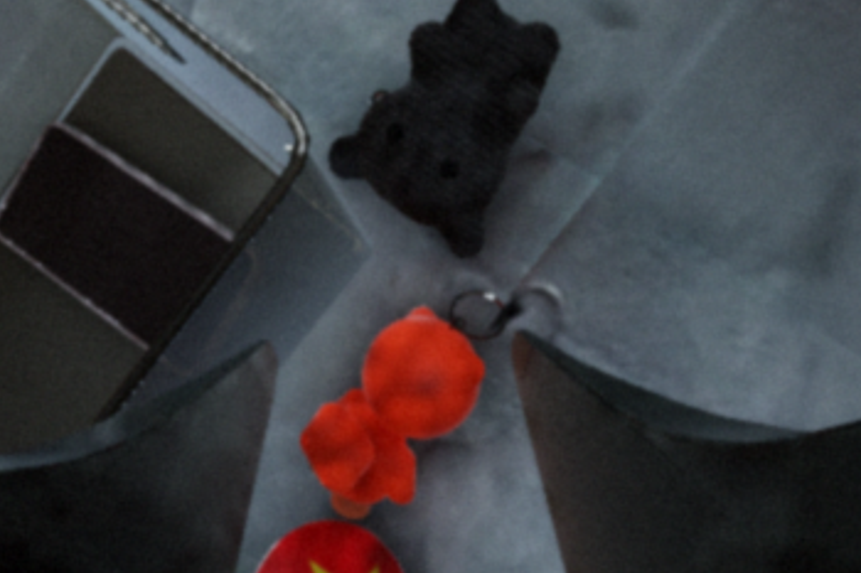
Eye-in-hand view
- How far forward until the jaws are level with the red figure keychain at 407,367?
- The red figure keychain at 407,367: 10 millimeters.
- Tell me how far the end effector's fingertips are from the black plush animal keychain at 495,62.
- I estimate 96 millimeters.
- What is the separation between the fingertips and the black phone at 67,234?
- About 192 millimeters straight-line.
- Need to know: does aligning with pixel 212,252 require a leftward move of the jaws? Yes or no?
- Yes.
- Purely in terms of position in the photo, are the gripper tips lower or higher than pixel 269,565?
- In the photo, the gripper tips appear higher than pixel 269,565.
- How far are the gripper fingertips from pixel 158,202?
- It measures 152 millimeters.
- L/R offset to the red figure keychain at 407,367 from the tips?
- Should be 5 millimeters to the right.
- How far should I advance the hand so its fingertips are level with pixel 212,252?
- Roughly 76 millimeters ahead of the tips.
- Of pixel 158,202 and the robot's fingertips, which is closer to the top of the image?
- Pixel 158,202 is closer to the top edge than the robot's fingertips.
